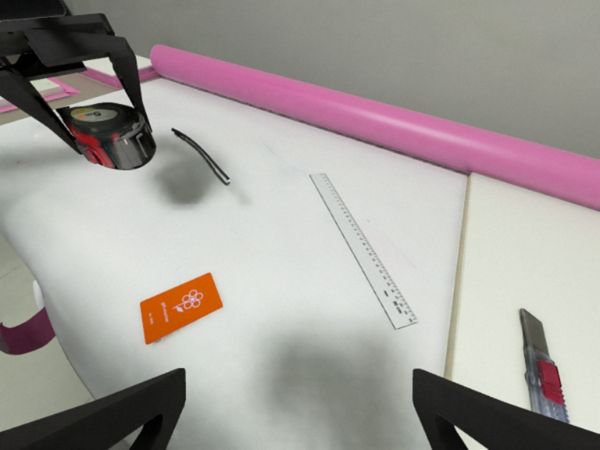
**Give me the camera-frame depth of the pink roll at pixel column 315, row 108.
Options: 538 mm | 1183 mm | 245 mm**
538 mm

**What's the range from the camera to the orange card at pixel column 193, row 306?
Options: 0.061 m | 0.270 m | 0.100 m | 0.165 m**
0.270 m

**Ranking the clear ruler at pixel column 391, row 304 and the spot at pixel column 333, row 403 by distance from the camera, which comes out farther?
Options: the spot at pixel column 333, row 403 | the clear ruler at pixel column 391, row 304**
the clear ruler at pixel column 391, row 304

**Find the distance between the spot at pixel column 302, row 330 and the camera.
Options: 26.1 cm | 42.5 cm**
26.1 cm

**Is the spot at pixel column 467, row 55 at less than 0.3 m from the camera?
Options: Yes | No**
No

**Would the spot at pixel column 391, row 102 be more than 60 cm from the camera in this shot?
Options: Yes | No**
Yes

